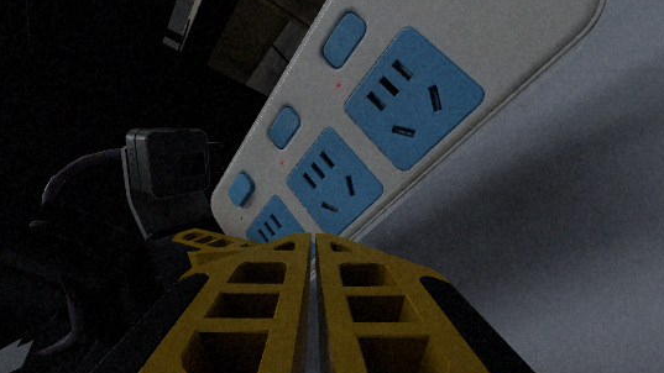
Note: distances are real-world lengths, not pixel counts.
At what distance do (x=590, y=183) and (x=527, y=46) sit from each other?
90 mm

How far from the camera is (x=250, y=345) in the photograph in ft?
0.15

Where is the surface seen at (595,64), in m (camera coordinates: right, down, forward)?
(0.122, -0.057, 0.150)

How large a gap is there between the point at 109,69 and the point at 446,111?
159.5cm

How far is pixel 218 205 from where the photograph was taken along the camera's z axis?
0.16 meters

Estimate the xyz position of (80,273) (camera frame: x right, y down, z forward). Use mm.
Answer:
(-175, 61, 198)

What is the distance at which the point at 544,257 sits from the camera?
142 millimetres

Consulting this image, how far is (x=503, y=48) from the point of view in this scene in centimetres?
8.4

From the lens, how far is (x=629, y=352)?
0.376 feet

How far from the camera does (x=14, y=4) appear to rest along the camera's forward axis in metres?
0.98

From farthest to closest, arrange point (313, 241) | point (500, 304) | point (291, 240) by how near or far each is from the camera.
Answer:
1. point (500, 304)
2. point (313, 241)
3. point (291, 240)

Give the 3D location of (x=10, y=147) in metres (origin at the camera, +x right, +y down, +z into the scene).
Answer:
(-1.245, -0.150, 1.083)

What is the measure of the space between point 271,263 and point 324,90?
7.2cm

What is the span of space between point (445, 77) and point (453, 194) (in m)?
0.11

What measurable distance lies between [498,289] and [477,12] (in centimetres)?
12.6

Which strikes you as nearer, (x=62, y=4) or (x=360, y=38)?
(x=360, y=38)

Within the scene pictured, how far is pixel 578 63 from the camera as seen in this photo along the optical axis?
0.15m

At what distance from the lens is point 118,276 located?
8.14 inches

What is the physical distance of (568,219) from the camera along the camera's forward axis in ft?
0.46

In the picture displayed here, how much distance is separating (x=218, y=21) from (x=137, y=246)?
115.1 centimetres

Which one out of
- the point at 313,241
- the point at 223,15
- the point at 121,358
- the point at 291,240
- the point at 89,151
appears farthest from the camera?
the point at 223,15

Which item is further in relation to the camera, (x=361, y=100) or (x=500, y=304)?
(x=500, y=304)
